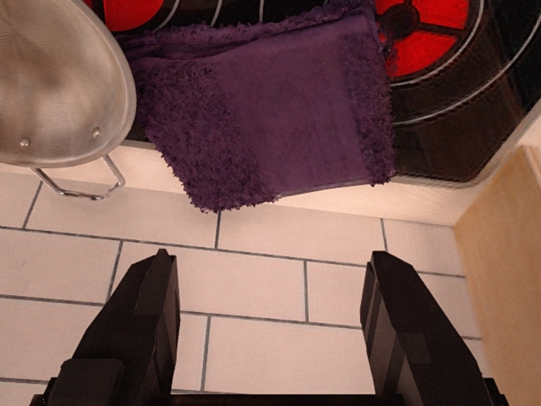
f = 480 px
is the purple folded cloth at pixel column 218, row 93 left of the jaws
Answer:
Yes
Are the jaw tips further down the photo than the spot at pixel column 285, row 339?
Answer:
No
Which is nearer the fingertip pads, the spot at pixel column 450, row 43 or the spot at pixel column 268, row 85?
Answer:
spot at pixel column 268, row 85
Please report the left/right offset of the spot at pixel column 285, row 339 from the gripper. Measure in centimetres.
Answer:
right 0.7
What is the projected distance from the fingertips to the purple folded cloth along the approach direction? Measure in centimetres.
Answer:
8.2
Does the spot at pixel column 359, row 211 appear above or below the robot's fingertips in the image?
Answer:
Above
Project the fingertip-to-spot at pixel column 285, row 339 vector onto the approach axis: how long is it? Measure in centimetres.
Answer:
5.7
